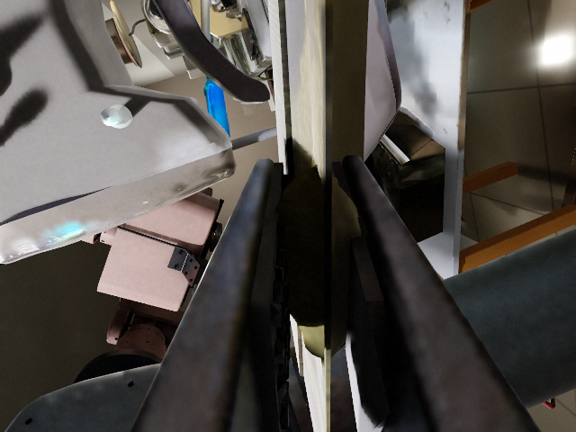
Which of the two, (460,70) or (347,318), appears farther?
(460,70)

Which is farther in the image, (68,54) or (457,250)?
(457,250)

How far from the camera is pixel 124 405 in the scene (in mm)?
470

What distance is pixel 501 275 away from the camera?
490 mm

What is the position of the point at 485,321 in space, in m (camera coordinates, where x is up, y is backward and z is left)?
(-0.119, -0.448, -0.223)

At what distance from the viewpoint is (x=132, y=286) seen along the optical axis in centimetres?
45.6

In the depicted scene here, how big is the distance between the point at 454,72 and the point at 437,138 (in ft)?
0.538

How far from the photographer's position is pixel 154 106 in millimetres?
229

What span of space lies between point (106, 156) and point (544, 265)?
0.500 m

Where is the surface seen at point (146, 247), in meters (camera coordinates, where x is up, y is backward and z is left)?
(-0.035, -0.447, 0.159)

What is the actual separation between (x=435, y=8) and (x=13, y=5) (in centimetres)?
69.5

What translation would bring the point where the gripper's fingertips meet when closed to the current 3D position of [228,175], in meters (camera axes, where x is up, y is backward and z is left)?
(0.027, -0.182, 0.046)

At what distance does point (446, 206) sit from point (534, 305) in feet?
1.617

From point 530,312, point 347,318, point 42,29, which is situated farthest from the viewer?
point 530,312

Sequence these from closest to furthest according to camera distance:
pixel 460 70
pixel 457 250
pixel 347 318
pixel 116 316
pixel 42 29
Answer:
1. pixel 347 318
2. pixel 42 29
3. pixel 460 70
4. pixel 116 316
5. pixel 457 250

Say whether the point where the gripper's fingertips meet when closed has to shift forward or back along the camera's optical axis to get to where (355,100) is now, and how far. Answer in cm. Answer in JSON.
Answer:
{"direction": "forward", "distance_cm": 11.4}

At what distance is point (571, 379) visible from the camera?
0.449m

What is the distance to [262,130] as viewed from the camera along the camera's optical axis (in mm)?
278

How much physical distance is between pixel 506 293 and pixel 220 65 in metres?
0.411

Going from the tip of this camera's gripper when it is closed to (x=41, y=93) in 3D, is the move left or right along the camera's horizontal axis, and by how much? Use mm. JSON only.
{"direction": "left", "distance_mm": 141}

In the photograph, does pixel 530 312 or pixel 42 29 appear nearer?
pixel 42 29

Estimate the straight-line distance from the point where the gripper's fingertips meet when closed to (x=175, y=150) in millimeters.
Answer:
165

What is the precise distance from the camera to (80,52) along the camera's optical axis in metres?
0.222

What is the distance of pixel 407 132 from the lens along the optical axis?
0.900 m

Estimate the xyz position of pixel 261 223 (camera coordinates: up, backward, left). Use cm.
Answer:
(-0.1, -6.0, 0.4)

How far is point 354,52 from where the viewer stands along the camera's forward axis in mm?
190

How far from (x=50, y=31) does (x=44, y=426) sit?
0.468 meters
